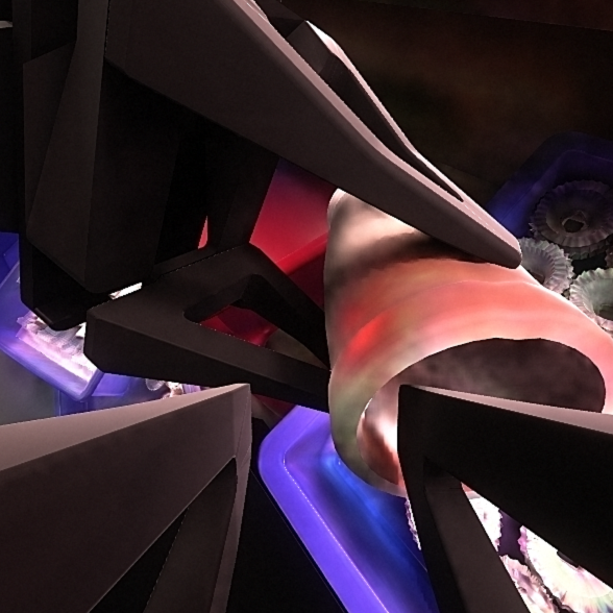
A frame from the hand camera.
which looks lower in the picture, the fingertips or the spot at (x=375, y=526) The spot at (x=375, y=526) is lower in the picture.
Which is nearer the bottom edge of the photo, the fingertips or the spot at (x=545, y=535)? The spot at (x=545, y=535) is nearer the bottom of the photo than the fingertips.
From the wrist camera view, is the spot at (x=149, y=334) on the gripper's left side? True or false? True
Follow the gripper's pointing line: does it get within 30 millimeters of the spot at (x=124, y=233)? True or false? False
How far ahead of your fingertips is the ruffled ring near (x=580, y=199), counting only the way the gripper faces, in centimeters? The ruffled ring near (x=580, y=199): 25.2 centimeters.
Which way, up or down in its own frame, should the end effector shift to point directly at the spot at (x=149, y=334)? In the gripper frame, pointing straight at the spot at (x=149, y=334) requires the gripper to move up.
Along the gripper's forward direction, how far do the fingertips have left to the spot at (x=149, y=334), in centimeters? Roughly 1.6 centimeters ahead of the tips.
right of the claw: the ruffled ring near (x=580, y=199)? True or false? True
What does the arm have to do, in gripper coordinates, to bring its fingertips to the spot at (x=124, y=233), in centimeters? Go 4.6 centimeters left, 3.6 centimeters up and 1.8 centimeters forward.
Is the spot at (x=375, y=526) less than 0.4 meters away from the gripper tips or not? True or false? True
